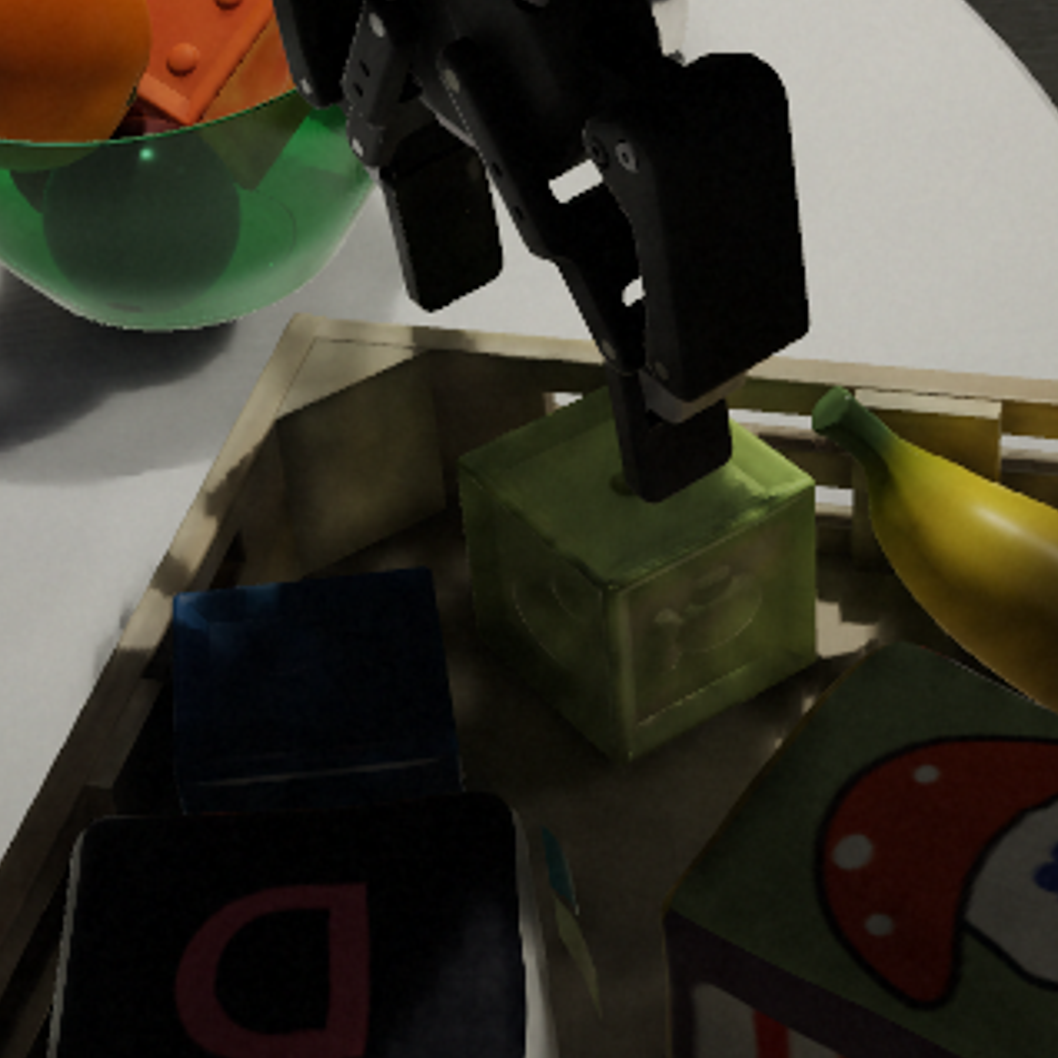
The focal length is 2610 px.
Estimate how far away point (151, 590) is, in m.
0.552
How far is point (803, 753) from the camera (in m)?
0.446
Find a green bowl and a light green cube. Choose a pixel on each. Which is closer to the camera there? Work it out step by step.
Green bowl: at (94, 247), depth ≈ 66.8 cm
Light green cube: at (560, 587), depth ≈ 54.9 cm
Depths: 54.9 < 66.8
Answer: light green cube
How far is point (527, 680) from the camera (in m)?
0.579
